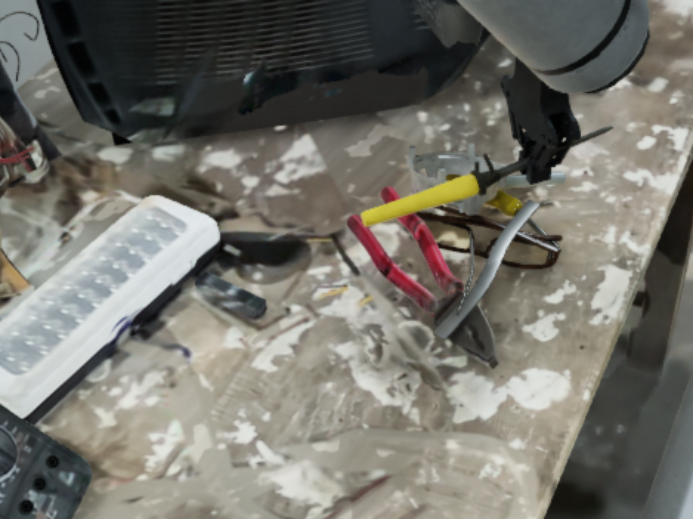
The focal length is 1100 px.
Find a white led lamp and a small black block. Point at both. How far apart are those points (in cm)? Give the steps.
White led lamp: pixel (98, 318), depth ~ 89.2 cm
Small black block: pixel (231, 296), depth ~ 93.0 cm
Gap across the image ~ 10.4 cm
Depth gap = 93.0 - 89.2 = 3.8 cm
Total distance = sqrt(gap across the image**2 + depth gap**2) = sqrt(10.4**2 + 3.8**2) = 11.1 cm
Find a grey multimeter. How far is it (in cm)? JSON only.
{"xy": [34, 478], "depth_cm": 77.1}
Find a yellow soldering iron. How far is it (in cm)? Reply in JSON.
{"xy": [396, 210], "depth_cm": 86.6}
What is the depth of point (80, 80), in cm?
103.0
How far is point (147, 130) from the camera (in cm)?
106.9
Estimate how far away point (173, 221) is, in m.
0.972
